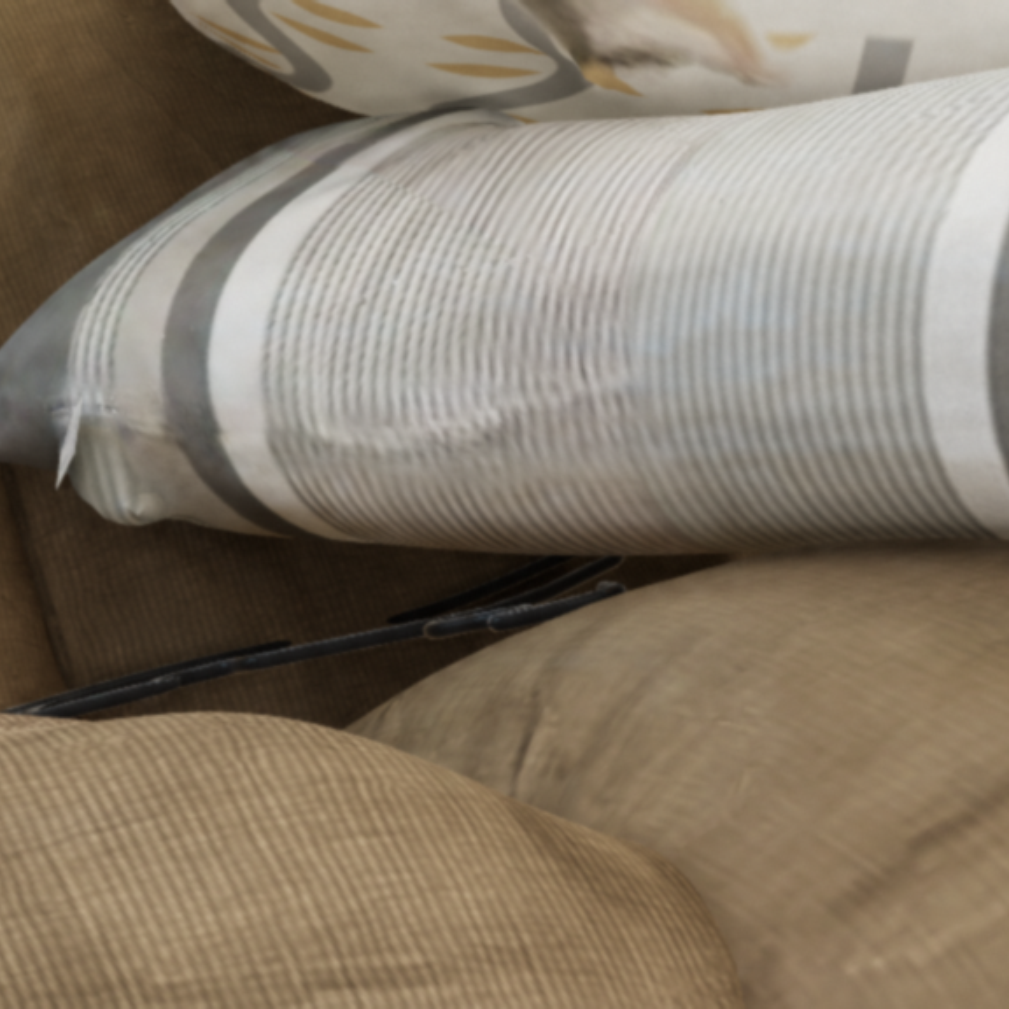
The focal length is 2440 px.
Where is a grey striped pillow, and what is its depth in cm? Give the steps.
Pixel: (431, 400)
Edges: (647, 117), (652, 555)
Apparent size = sqrt((652 - 647)^2 + (555 - 117)^2) = 438 px
Real size ≈ 17.1 cm
Depth = focal length * real size / apparent size = 2440 * 17.1 / 438 = 95.3 cm
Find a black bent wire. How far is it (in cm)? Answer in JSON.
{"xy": [508, 619], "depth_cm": 91.7}
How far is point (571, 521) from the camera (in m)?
0.916
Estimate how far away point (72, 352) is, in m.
1.011
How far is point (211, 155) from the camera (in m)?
1.204
